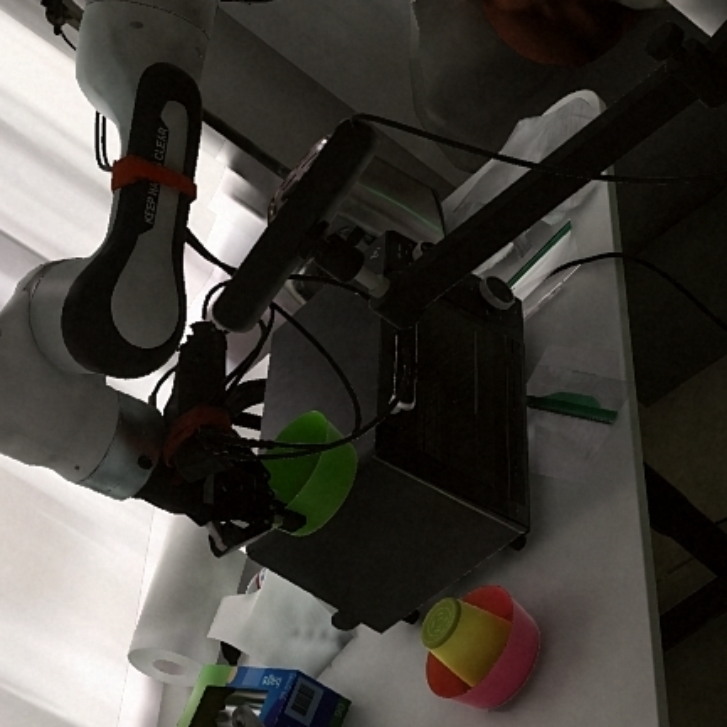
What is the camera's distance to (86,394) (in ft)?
4.84

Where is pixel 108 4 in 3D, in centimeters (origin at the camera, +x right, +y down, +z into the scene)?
(-21.3, -30.0, 149.5)

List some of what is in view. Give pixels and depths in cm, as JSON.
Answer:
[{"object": "zip bag", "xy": [562, 438], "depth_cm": 185.9}]

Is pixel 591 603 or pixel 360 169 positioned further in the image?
pixel 591 603

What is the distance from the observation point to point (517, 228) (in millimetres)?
1233

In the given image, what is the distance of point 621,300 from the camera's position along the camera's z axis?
6.329ft

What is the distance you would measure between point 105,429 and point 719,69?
0.60m

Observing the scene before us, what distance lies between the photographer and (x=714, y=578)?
2714 mm

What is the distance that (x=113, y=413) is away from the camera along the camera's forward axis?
1481 millimetres

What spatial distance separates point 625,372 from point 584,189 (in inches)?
13.37

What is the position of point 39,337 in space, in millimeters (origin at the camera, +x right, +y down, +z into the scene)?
(-266, -22, 1456)

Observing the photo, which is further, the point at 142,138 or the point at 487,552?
the point at 487,552

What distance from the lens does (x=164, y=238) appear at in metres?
1.42

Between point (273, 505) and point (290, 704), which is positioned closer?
point (273, 505)

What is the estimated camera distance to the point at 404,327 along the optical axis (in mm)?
1300

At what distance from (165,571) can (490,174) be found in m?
0.64

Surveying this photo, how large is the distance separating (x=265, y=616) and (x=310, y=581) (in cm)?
23.9

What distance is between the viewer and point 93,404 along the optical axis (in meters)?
1.47
